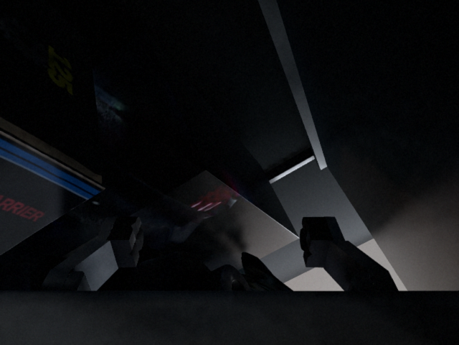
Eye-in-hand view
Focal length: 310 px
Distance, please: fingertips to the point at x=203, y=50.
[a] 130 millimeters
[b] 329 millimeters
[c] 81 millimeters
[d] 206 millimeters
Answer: [b] 329 millimeters
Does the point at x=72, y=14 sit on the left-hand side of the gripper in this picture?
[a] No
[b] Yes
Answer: [b] Yes
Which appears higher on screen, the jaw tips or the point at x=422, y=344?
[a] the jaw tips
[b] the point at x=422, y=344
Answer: [a] the jaw tips
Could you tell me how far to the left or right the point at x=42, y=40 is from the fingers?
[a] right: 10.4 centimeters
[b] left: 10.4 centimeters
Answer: [b] left: 10.4 centimeters
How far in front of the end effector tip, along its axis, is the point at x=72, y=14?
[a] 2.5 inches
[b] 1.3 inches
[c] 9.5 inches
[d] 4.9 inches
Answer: [c] 9.5 inches
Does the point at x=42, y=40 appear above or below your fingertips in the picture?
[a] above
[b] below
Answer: [a] above
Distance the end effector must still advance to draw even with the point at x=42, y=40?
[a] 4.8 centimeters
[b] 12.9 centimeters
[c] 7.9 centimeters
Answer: [c] 7.9 centimeters
